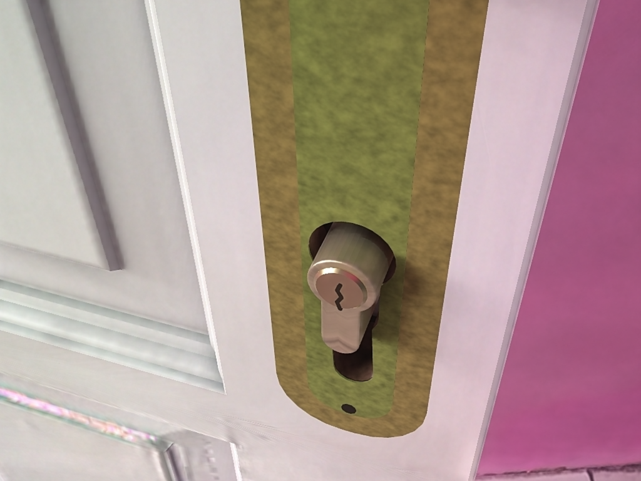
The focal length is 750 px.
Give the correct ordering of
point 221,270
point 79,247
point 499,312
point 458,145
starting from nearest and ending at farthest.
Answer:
point 458,145
point 499,312
point 221,270
point 79,247

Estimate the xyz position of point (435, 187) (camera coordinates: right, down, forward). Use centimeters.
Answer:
(2.4, -1.1, 15.7)

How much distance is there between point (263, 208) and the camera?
178 mm

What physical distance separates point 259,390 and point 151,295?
4.6 centimetres

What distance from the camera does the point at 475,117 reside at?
14.2 cm

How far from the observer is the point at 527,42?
129 mm

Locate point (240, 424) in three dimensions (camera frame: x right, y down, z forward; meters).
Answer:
(-0.027, 0.063, 0.255)

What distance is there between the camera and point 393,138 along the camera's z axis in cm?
15.1

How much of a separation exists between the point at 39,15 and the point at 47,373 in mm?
149

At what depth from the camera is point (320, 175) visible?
16.5 cm

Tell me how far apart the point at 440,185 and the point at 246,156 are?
4.4 centimetres

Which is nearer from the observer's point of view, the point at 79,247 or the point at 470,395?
the point at 470,395

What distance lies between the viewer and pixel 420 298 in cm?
18.1

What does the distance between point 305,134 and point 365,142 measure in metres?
0.013

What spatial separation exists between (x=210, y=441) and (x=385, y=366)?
12.3cm

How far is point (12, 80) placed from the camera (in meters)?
0.187

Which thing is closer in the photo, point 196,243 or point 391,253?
point 391,253

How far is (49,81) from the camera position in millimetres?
184

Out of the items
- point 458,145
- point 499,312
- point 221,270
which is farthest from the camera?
point 221,270

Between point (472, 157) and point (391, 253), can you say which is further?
point (391, 253)

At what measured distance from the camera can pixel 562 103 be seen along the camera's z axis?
0.441 ft

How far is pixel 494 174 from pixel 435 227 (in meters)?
0.020

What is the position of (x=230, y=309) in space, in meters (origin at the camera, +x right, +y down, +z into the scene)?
(-0.025, 0.019, 0.211)
